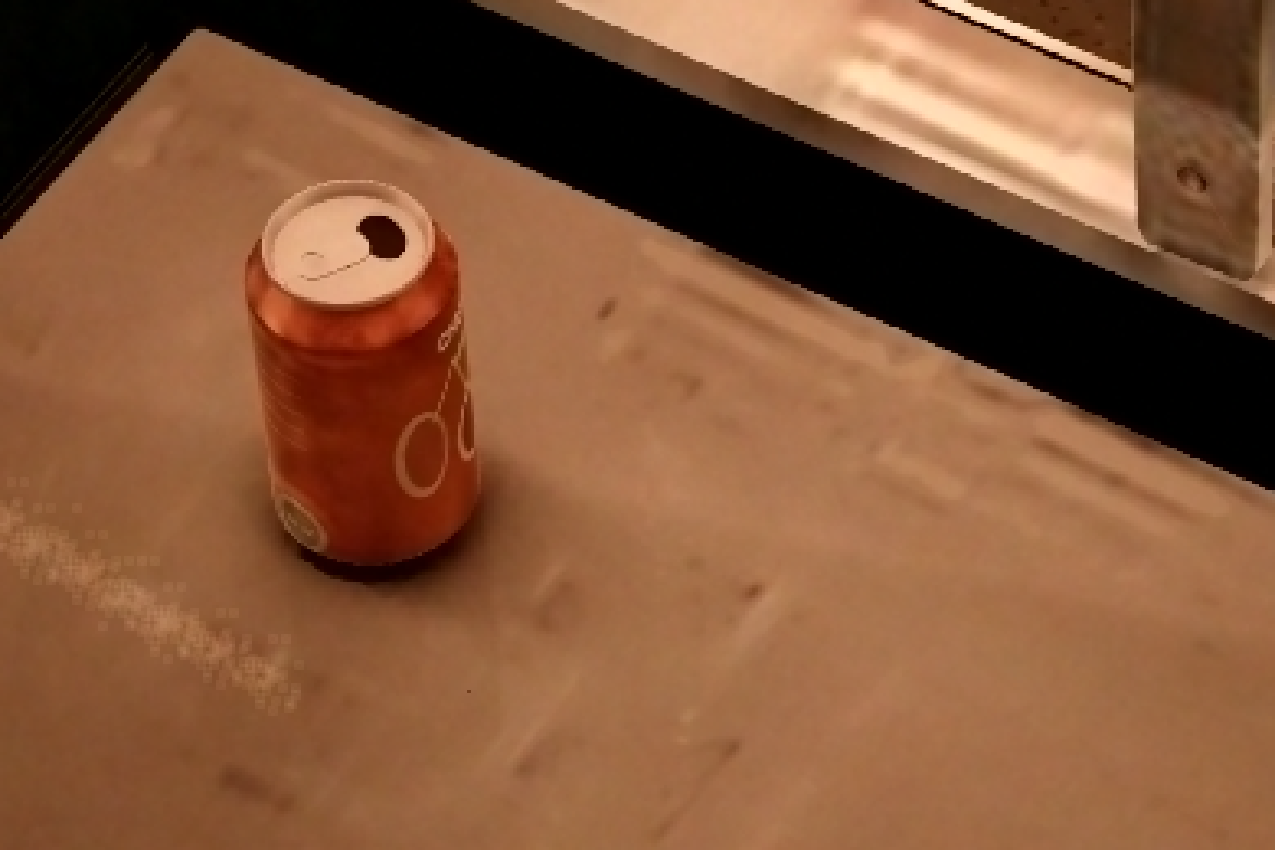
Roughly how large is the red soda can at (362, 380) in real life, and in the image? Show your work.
True size ≈ 12.8 cm
Edge pixels: (341, 179), (382, 565)
Apparent size = √((382 − 341)² + (565 − 179)²) = 388 px
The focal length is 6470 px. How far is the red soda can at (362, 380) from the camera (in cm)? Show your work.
Distance from the camera = focal length × true size ÷ apparent size = 6470 × 12.8 ÷ 388 = 213.4 cm
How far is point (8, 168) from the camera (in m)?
2.674
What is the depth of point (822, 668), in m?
2.033
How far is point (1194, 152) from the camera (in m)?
2.180
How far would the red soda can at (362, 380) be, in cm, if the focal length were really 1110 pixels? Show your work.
Distance from the camera = focal length × true size ÷ apparent size = 1110 × 12.8 ÷ 388 = 36.6 cm
